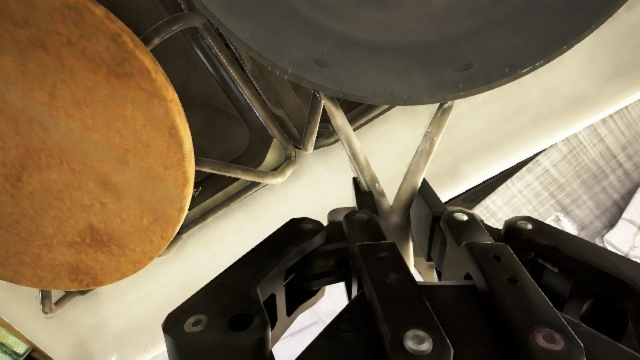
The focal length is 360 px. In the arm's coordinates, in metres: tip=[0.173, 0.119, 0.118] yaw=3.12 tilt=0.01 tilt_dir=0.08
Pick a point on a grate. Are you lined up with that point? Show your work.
Grate: pixel (203, 23)
Spot straight below the gripper: (365, 146)
Gap right in the picture: about -0.098 m
Gap up in the picture: about 0.076 m
Picture right, in the arm's axes = (cos(yaw), sin(yaw)) = (cos(3.12), sin(3.12)) = (-1.000, 0.022)
Picture up, in the arm's axes = (-sin(yaw), cos(yaw)) = (-0.022, -1.000)
Move = gap right * picture right + gap up * picture up = -0.098 * (-1.000, 0.022) + 0.076 * (-0.022, -1.000) = (0.096, -0.078) m
New position = tip + move = (0.173, 0.119) + (0.096, -0.078) = (0.269, 0.041) m
Distance to move = sqrt(0.096^2 + (-0.078)^2) = 0.124 m
Lined up (within 0.02 m)? 0.124 >= 0.02, so no
